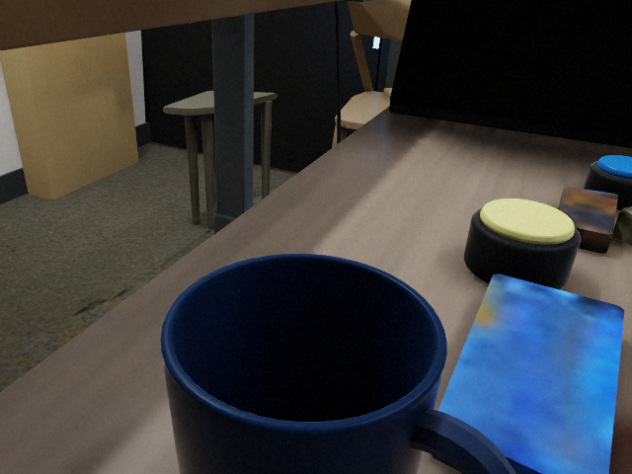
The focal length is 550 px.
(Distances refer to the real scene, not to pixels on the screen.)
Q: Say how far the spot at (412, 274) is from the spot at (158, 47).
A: 94.0in
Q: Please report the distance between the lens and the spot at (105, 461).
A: 8.3in
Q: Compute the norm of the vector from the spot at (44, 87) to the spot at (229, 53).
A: 48.8in
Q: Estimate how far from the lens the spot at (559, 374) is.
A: 9.5in
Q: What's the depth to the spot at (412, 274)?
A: 13.6in
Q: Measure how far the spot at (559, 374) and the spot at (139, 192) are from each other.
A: 82.8in
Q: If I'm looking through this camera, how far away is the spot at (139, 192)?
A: 85.4in
